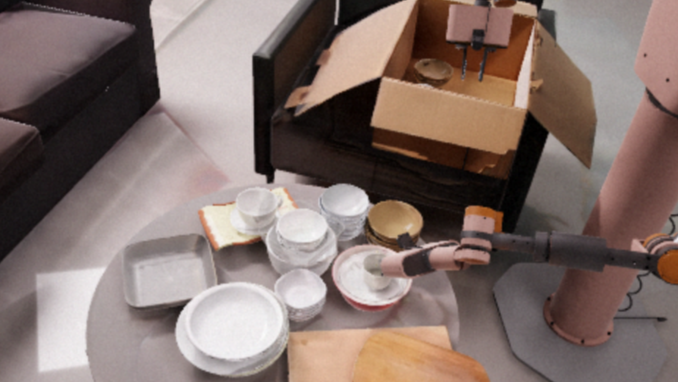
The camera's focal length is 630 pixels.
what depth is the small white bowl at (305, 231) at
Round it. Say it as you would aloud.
One hundred forty-five centimetres
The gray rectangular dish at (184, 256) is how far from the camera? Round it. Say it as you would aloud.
One hundred forty-eight centimetres
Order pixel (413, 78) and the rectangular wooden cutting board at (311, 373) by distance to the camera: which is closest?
The rectangular wooden cutting board at (311, 373)
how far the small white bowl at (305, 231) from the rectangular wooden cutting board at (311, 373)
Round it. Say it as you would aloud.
Thirty-four centimetres
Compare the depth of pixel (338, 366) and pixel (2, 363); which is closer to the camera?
Pixel (338, 366)
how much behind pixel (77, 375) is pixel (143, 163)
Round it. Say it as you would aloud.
Seventy-one centimetres
